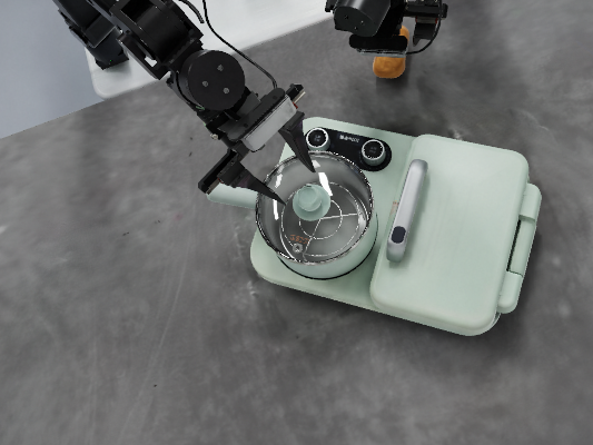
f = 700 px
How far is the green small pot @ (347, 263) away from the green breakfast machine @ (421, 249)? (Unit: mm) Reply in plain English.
It comes to 99 millimetres.

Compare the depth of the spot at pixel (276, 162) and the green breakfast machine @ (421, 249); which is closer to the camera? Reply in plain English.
The green breakfast machine @ (421, 249) is closest.

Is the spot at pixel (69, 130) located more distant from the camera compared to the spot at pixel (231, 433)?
Yes.

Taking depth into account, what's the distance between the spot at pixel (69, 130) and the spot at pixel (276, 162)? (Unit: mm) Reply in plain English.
Estimated: 367 millimetres.

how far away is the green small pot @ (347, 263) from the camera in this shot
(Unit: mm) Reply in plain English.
The depth is 936 millimetres.

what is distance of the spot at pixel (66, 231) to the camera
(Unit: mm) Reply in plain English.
The depth is 1139 millimetres.

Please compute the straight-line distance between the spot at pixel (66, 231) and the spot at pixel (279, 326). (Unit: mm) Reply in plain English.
Straight line: 388 millimetres.

